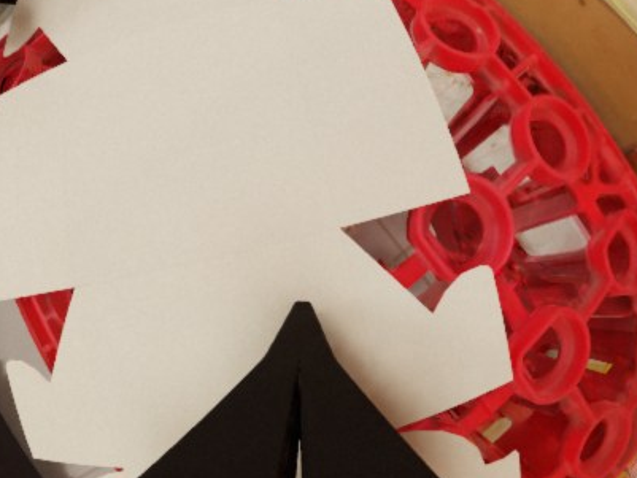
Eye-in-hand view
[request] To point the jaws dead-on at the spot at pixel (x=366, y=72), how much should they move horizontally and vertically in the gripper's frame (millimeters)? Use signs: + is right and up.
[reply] 23, 64
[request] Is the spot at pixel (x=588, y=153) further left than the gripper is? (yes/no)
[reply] no
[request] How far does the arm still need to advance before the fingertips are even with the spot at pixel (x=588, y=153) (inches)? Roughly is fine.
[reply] 2
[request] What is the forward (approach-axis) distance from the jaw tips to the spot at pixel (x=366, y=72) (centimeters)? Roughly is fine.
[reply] 7
